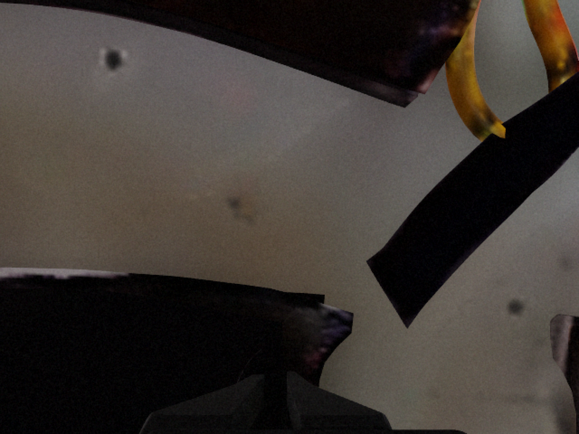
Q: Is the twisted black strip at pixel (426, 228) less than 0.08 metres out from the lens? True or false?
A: False
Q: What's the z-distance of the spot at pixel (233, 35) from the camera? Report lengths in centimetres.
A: 16.8 centimetres
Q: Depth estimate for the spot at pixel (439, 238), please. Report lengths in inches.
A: 7.2 inches
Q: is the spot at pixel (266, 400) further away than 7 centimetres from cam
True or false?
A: True
